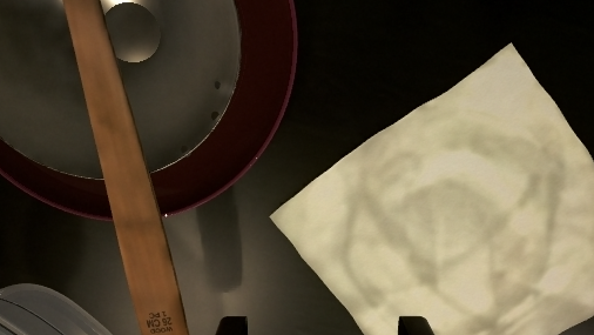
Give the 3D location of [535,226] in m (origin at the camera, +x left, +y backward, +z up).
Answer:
(-0.136, -0.295, -0.033)

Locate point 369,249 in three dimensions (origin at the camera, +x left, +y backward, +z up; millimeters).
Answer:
(-42, -302, -48)

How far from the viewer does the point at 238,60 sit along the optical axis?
226 mm

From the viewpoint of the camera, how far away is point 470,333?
309 mm

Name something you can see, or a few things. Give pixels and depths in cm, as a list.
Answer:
- wooden spoon (130,225): 23.8 cm
- white napkin (504,266): 30.0 cm

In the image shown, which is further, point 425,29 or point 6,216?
point 6,216

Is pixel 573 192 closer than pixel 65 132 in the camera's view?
No

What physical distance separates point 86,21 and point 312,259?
0.171 m

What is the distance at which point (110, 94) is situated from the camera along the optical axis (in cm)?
22.2

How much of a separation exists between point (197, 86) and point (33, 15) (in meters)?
0.084

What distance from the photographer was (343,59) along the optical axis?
28.4 cm

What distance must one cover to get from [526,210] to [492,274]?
0.042m

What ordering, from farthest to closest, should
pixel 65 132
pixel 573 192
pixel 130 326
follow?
pixel 130 326, pixel 573 192, pixel 65 132

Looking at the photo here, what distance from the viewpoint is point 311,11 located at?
28.0 cm

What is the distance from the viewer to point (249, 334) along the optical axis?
12.50 inches

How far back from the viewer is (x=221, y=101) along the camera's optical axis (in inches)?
9.81

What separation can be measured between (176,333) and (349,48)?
170 millimetres

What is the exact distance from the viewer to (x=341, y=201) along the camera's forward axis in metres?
0.297
